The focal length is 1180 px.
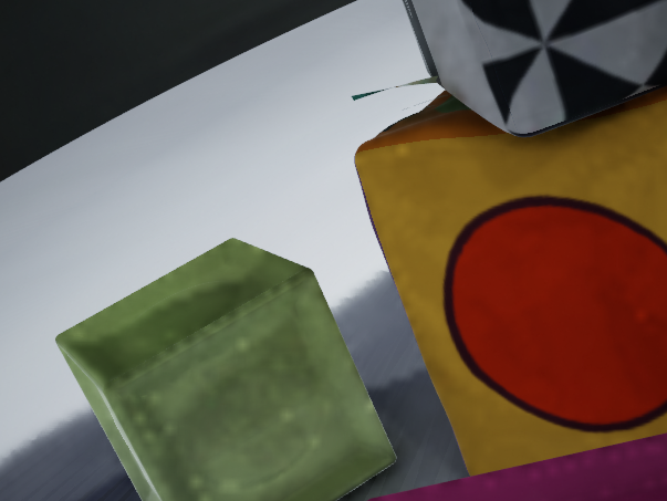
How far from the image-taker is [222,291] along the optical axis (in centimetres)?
28.1

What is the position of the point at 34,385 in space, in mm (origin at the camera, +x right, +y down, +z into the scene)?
(-111, 50, 440)

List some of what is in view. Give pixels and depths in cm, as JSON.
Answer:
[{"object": "light green cube", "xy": [238, 439], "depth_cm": 26.5}]

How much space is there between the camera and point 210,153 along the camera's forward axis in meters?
0.696

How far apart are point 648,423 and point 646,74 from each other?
0.068m

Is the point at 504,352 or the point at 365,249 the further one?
the point at 365,249

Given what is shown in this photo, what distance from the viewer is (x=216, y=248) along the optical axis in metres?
0.310

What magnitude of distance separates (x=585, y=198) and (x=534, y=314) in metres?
0.029

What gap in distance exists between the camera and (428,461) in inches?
10.93

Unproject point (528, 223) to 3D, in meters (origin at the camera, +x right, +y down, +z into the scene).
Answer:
(0.035, -0.005, 0.216)

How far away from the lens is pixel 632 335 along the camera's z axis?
0.215m

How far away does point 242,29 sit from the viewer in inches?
45.39

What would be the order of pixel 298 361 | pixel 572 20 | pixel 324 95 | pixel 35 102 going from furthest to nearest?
pixel 35 102 → pixel 324 95 → pixel 298 361 → pixel 572 20

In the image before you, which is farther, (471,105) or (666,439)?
(471,105)

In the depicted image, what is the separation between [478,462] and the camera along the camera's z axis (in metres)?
0.253

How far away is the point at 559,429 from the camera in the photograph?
0.233 metres

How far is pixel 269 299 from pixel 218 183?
0.363m
